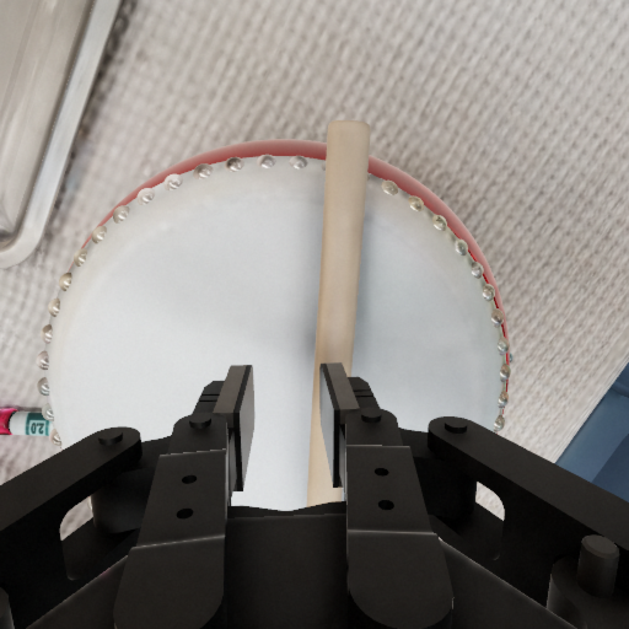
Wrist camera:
> How far from the camera would you say the surface at x=270, y=492 is (millimeters)? Format: JSON
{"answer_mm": 226}
> Does the camera see the surface at x=464, y=250 at a greater distance than the surface at x=79, y=451? Format: JSON
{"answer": true}
> Need depth of the surface at x=430, y=354 from the camera. Use millimeters. Format: JSON
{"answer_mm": 210}
> Which one is less deep in the scene, the surface at x=374, y=333 or the surface at x=241, y=564? Format: JSON
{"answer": "surface at x=241, y=564"}
> i need the depth for the surface at x=536, y=552
Use millimeters. Format: JSON
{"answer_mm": 87}
> The surface at x=79, y=451 to the surface at x=536, y=552, how far (millimeters)? Format: JSON
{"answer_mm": 90}
> Q: distance between the surface at x=374, y=333 and the surface at x=270, y=492 (millimeters)? Format: JSON
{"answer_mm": 90}
